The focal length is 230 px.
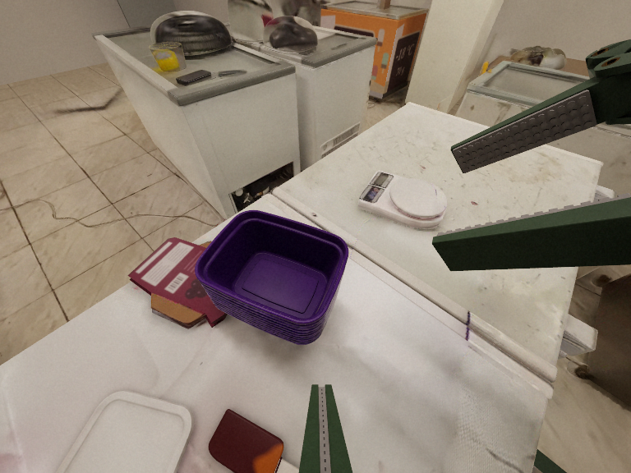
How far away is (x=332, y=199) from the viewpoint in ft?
1.814

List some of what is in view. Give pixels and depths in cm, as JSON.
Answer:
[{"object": "white kitchen scale", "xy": [405, 202], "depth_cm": 49.7}, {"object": "spatula", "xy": [238, 445], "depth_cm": 27.5}, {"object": "black dome", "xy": [191, 25], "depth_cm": 118.7}, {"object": "purple plastic container", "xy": [271, 254], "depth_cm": 36.8}, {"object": "white freezer lid handle", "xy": [571, 344], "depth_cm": 38.1}]

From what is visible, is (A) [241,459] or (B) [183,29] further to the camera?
(B) [183,29]

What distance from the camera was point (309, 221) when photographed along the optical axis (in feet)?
1.666

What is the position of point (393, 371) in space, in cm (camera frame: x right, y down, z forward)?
(11.1, 19.2, 33.0)

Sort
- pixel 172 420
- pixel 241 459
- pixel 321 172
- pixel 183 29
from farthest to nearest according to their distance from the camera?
pixel 183 29, pixel 321 172, pixel 172 420, pixel 241 459

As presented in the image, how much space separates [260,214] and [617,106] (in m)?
0.317

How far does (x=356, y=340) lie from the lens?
356 mm

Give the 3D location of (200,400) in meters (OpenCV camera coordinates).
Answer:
(-0.152, 0.217, 0.309)

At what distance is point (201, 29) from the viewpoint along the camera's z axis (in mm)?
1204

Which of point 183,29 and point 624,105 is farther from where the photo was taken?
point 183,29

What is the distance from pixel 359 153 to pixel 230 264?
515 millimetres

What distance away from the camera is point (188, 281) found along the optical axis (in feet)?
1.320

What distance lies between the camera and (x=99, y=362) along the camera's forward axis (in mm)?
336

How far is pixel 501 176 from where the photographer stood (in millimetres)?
612

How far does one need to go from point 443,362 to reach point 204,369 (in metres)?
0.343

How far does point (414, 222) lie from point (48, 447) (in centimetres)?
63.1

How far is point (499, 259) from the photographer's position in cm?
10.6
